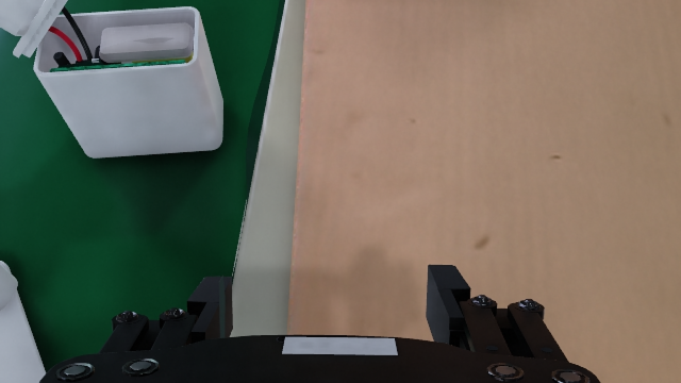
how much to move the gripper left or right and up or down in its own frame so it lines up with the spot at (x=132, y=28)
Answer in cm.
left 7.6 cm, then up 7.4 cm
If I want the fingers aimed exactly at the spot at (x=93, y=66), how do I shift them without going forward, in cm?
left 8.8 cm, then up 6.0 cm
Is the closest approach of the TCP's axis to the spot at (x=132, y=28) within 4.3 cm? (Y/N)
N
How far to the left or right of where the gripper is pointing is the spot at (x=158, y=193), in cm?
left 7.3 cm
